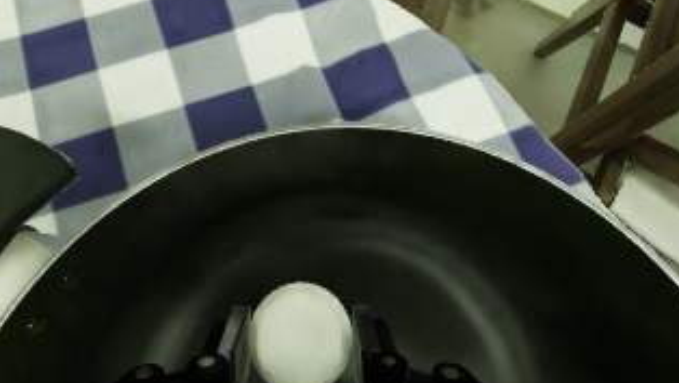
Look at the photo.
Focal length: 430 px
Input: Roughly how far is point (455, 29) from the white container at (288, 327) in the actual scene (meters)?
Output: 1.107 meters
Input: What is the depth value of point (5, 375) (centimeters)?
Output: 13.9 centimeters
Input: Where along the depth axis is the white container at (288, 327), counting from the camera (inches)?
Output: 5.9 inches
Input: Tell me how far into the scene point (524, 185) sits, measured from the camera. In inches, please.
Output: 6.1 inches
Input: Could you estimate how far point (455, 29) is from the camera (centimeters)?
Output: 110.1 centimeters
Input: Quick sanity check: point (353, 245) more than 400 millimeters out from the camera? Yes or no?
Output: No
